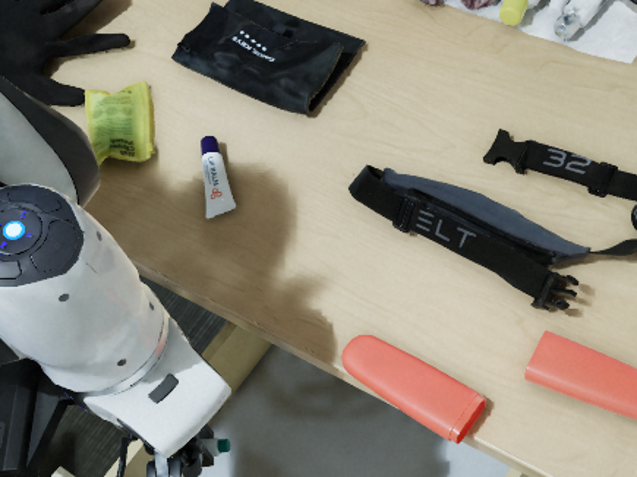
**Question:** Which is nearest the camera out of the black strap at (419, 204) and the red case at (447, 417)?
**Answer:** The red case sits closer.

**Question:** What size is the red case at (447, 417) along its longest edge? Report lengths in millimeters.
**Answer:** My estimate is 120 mm.

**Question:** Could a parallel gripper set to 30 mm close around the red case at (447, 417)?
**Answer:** No

